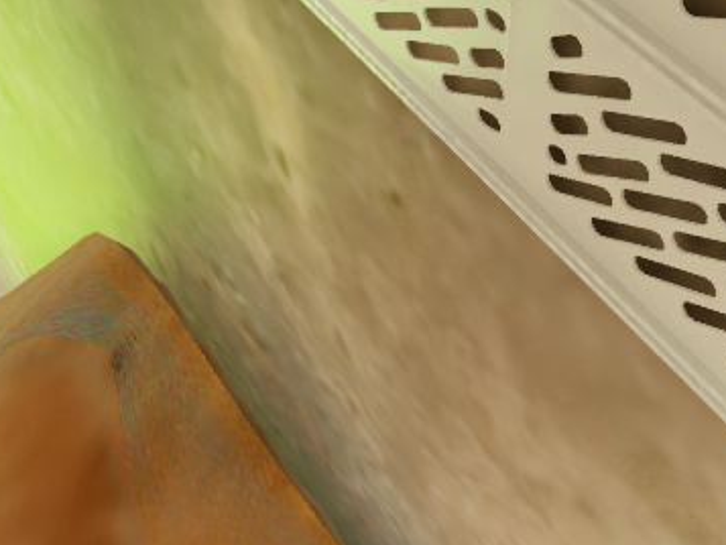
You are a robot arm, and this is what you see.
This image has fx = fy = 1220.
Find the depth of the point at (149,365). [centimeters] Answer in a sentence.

The depth of the point at (149,365) is 71.6 cm.

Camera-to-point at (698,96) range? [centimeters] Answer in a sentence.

Along the camera's viewing axis, the point at (698,96) is 26.2 cm out.

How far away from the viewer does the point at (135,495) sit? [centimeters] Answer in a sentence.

Along the camera's viewing axis, the point at (135,495) is 65.9 cm out.

